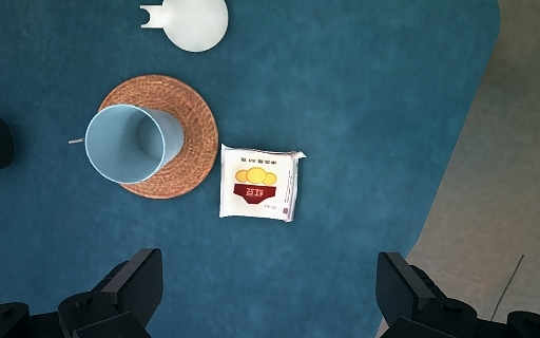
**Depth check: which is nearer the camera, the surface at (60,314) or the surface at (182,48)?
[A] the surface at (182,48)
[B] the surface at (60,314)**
[B] the surface at (60,314)

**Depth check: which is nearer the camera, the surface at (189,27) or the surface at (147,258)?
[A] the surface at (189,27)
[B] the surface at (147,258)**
[B] the surface at (147,258)

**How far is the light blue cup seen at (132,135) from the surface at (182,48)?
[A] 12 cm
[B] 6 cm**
[A] 12 cm

